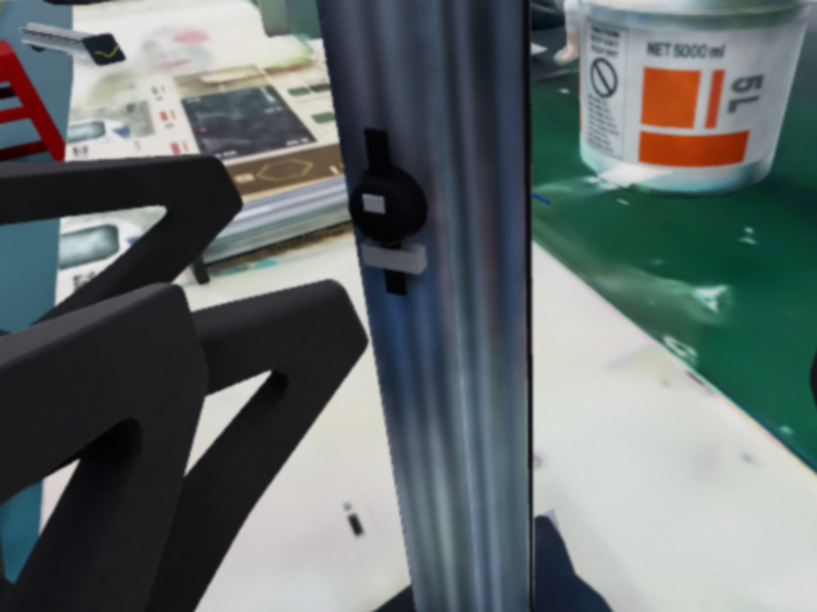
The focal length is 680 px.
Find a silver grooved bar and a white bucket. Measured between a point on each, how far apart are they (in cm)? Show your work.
Silver grooved bar: at (431, 156), depth: about 11.9 cm
White bucket: at (743, 0), depth: about 51.0 cm
Difference across the image: about 26.6 cm
Depth difference = 51.0 - 11.9 = 39.1 cm
Straight-line distance = sqrt(difference across the image^2 + depth difference^2) = sqrt(26.6^2 + 39.1^2) = 47.3 cm
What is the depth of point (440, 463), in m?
0.16
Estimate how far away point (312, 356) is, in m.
0.11
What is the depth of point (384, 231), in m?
0.12
